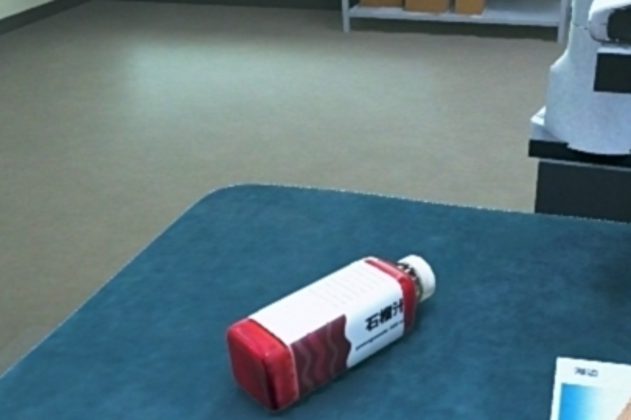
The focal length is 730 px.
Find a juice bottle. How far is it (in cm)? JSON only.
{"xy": [302, 339], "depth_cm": 53.2}
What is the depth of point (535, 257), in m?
0.724
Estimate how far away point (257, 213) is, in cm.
81.3
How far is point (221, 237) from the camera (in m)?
0.771
